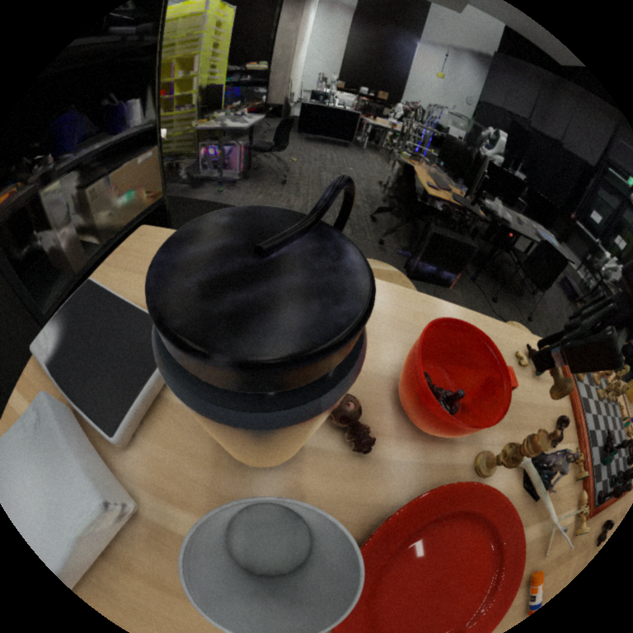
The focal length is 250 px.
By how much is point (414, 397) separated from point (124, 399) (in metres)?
0.291

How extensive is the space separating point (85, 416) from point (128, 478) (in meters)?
0.076

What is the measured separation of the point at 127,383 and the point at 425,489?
0.337 m

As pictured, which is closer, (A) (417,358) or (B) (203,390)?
(B) (203,390)

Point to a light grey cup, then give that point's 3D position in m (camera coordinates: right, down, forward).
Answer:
(276,580), at (-0.034, 0.226, 0.130)

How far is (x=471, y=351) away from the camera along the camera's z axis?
29.1 centimetres

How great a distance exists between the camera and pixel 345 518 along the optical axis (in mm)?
190

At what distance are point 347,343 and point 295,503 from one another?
103mm

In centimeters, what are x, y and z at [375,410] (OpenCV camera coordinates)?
(6.7, 10.7, 27.1)

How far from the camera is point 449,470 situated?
233 mm

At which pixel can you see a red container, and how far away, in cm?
[449,353], 31.1 cm

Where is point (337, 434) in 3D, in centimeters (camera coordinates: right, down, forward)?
(2.2, 12.5, 24.7)

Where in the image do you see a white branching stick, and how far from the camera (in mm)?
(532, 472), 212 mm

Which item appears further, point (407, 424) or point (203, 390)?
point (407, 424)

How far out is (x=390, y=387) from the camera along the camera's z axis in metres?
0.293

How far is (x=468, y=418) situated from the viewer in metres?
0.263

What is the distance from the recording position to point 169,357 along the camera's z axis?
71mm

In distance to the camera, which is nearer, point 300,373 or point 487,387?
point 300,373

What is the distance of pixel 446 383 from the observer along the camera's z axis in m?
0.308

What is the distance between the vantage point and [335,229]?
0.094m
